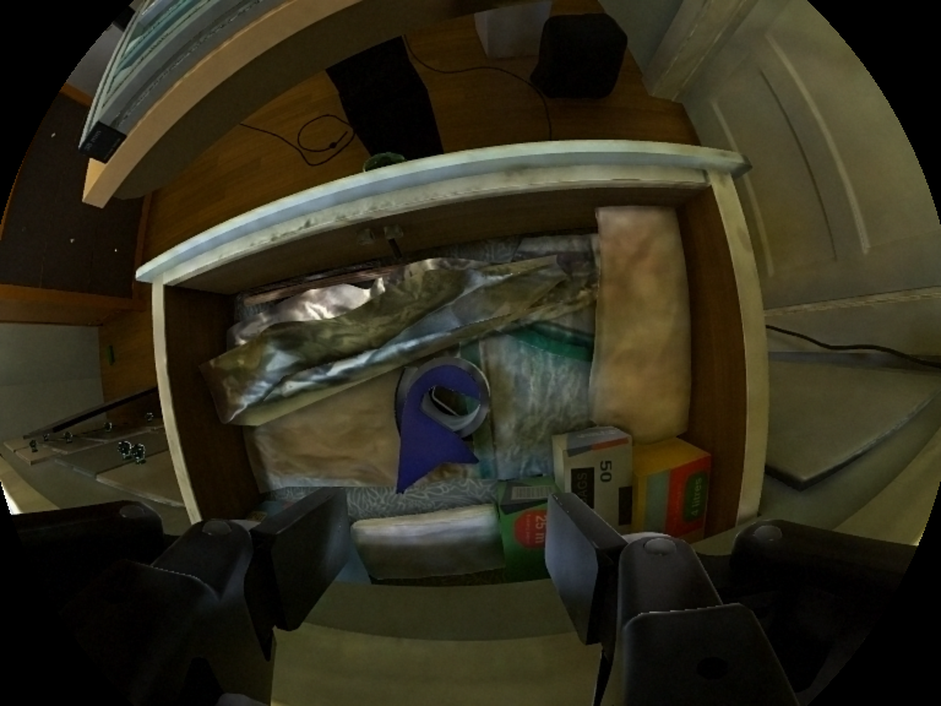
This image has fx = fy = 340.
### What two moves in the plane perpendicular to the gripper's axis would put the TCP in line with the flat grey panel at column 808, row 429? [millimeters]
Right: 349 millimeters / down: 14 millimeters.

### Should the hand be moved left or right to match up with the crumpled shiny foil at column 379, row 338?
Left.

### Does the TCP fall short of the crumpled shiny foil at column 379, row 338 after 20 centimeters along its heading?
No.

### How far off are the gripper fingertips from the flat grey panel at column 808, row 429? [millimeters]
~372 millimeters.

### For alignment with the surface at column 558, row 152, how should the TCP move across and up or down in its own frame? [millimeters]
Right: 50 millimeters / up: 153 millimeters.

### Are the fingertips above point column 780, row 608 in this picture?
Yes.

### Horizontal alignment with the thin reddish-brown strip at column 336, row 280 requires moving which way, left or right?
Left.

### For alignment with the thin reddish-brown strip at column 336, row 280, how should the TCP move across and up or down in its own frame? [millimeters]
Left: 97 millimeters / up: 122 millimeters.

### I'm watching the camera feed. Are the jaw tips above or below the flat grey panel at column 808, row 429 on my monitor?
Below.

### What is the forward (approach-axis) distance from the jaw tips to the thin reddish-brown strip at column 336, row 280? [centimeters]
~14.3 centimeters.

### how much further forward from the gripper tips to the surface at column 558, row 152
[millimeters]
~40 millimeters.

